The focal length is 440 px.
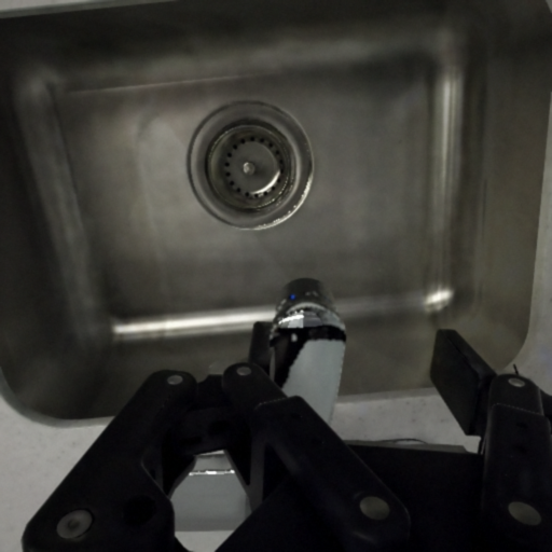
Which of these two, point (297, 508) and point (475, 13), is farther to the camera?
point (475, 13)

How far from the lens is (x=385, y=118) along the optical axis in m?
0.402

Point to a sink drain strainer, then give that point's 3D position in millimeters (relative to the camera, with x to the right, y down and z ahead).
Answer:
[251, 161], at (-24, -115, 440)

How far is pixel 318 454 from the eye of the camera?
0.280 ft

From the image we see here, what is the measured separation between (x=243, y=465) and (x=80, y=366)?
0.346 metres

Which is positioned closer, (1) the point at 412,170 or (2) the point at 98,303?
(1) the point at 412,170

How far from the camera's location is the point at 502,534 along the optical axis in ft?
0.233

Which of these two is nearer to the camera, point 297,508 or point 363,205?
point 297,508

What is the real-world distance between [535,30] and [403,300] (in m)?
0.253

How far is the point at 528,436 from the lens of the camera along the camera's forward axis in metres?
0.094

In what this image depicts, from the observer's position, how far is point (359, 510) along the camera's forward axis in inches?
2.87

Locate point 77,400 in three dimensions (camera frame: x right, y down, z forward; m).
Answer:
(-0.168, 0.105, 0.372)

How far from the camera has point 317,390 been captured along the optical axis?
14.8cm

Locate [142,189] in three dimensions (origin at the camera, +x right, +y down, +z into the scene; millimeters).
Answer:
(-126, -82, 419)

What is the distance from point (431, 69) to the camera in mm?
389

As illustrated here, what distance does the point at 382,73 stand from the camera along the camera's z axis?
390mm

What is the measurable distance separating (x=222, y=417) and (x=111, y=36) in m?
0.340

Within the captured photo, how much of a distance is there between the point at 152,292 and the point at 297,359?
1.104 feet
